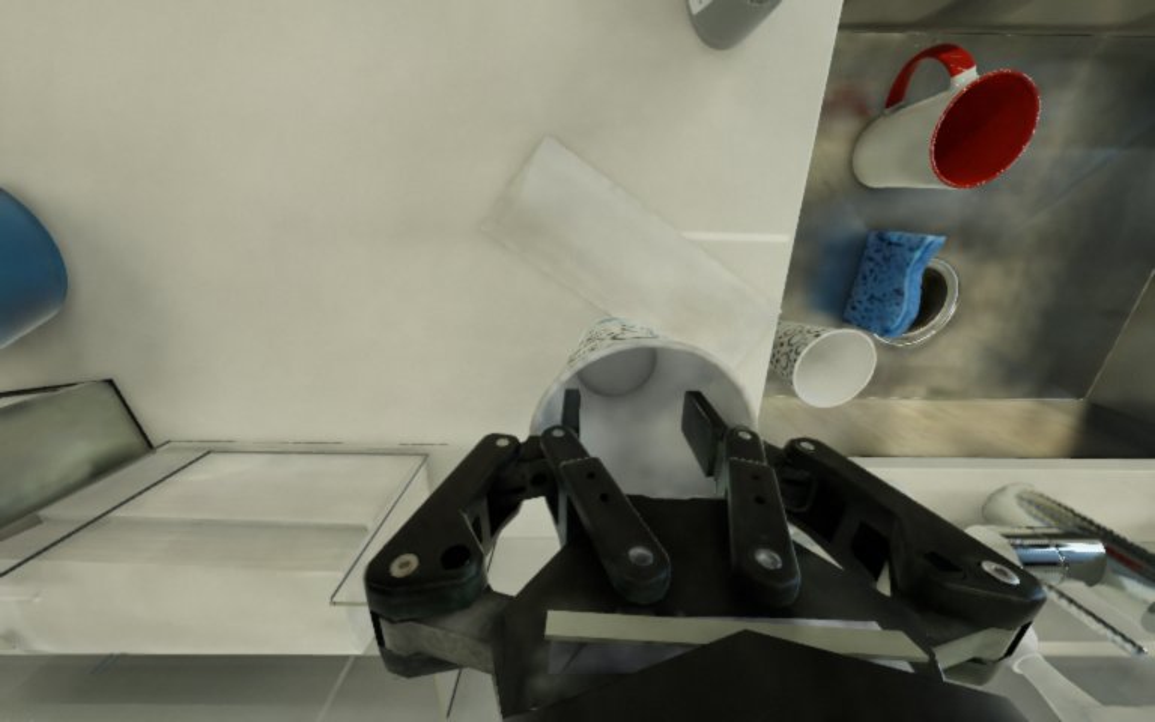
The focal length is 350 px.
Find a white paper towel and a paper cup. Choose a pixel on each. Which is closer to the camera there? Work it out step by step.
White paper towel: at (587, 230), depth ≈ 27.4 cm
Paper cup: at (844, 369), depth ≈ 40.7 cm
Depths: 27.4 < 40.7
Answer: white paper towel
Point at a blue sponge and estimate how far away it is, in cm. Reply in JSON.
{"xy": [891, 306], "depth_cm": 40.8}
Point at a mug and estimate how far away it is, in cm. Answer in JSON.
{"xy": [973, 137], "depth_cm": 34.8}
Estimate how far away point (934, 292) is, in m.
0.488
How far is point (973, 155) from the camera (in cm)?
34.7
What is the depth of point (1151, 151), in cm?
40.6
